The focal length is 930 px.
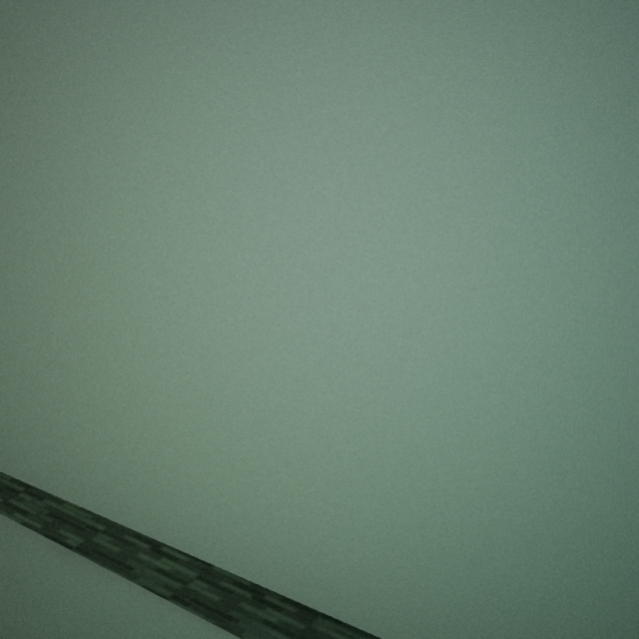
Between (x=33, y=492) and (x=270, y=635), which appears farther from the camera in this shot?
(x=33, y=492)

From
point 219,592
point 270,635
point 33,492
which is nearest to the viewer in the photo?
point 270,635

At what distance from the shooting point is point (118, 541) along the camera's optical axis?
3168 mm

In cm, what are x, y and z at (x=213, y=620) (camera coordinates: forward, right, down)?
(280.1, -31.9, 90.4)

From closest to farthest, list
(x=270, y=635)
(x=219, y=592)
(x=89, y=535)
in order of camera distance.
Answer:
(x=270, y=635) → (x=219, y=592) → (x=89, y=535)

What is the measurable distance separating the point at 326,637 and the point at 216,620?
1.113ft

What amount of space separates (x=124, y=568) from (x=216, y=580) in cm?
30.9

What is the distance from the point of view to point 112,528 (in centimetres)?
323.9

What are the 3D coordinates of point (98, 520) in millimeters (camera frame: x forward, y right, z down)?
(3282, -778, 708)

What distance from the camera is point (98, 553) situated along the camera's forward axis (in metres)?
3.102

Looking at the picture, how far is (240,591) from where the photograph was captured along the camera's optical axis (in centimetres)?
293.2

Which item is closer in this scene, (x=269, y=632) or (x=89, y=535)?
(x=269, y=632)

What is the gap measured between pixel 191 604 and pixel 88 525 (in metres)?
0.585

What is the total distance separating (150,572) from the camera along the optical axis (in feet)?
9.884

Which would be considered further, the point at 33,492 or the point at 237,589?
the point at 33,492

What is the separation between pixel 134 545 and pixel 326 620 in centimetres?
74.4

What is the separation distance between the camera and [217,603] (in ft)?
9.434

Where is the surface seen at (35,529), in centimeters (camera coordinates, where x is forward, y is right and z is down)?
(322.3, -98.2, 72.6)

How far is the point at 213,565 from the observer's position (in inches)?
120.25

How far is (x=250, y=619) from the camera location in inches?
110.60

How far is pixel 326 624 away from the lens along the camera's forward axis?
2.796 m

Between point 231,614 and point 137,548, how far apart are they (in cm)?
47.6

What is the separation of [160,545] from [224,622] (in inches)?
18.13
